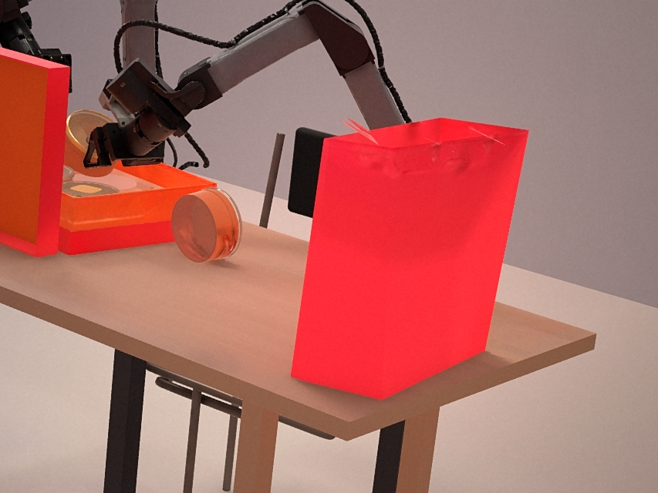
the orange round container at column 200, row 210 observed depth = 2.6 m.
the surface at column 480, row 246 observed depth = 2.3 m.
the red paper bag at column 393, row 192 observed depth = 2.1 m.
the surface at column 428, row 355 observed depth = 2.3 m.
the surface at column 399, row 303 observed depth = 2.2 m.
